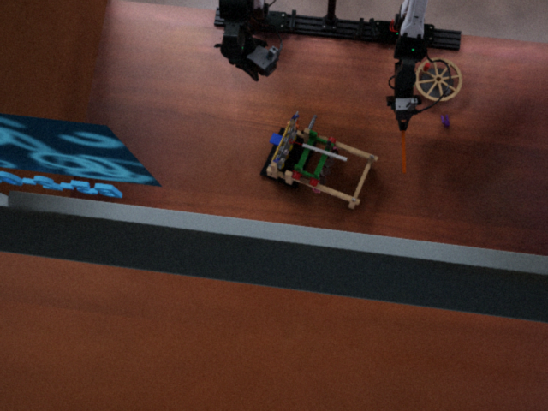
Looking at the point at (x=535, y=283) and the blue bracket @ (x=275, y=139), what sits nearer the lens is the point at (x=535, y=283).
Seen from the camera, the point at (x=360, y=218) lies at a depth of 1.93 m.
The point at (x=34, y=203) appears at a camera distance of 1.59 m.
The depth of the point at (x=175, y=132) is 2.03 m.
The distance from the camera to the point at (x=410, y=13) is 1.71 m.
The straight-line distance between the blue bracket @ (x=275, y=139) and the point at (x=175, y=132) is 0.36 m.
